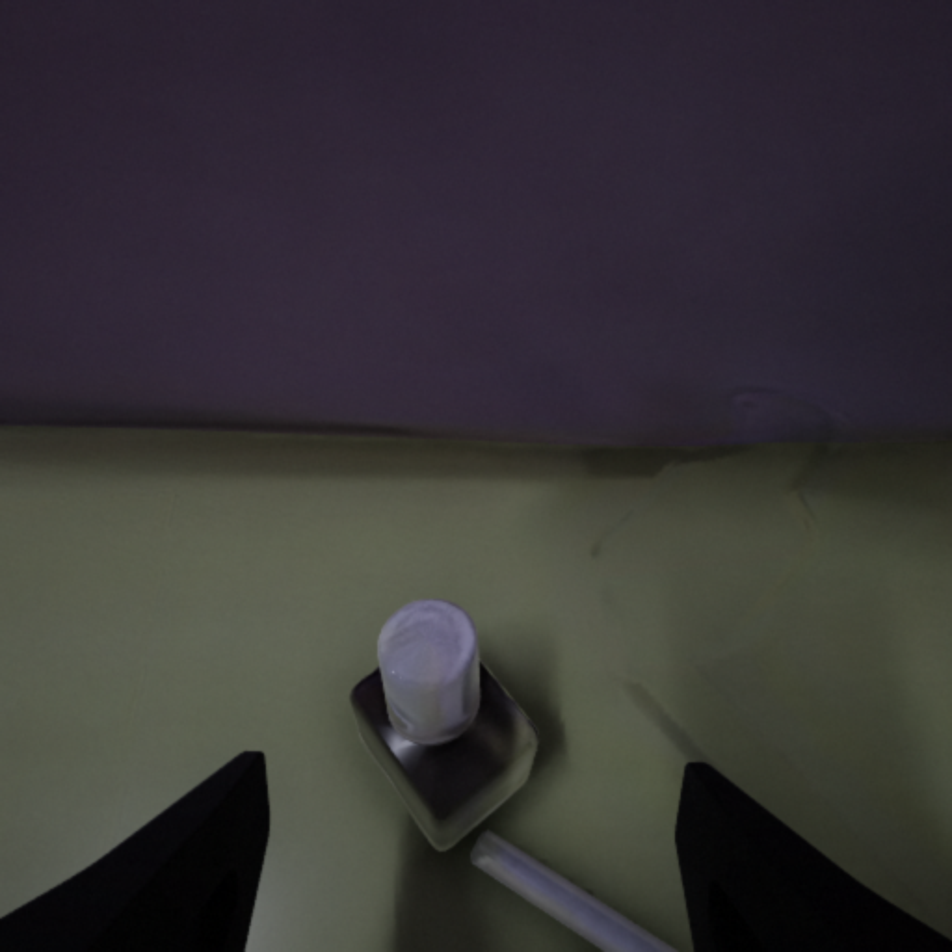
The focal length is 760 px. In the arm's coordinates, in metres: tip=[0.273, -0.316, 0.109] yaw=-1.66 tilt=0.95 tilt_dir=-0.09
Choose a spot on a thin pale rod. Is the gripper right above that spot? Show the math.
Thin pale rod: pixel (623, 932)
Where the gripper would land: (465, 855)
Offset right in the picture ≈ 0.030 m
Offset up in the picture ≈ -0.014 m
Picture right, in the arm's axes = (cos(yaw), sin(yaw)) = (cos(-1.66), sin(-1.66)) = (-0.089, -0.996)
Picture up, in the arm's axes = (-sin(yaw), cos(yaw)) = (0.996, -0.089)
Move = offset right · picture right + offset up · picture up = 0.030 · (-0.089, -0.996) + (-0.014) · (0.996, -0.089) = (-0.017, -0.029) m
Target = tip + move = (0.273, -0.316) + (-0.017, -0.029) = (0.256, -0.345) m
Distance to move = √((-0.017)² + (-0.029)²) = 0.034 m
Lined up (within 0.02 m)? 0.034 ≥ 0.02, so no
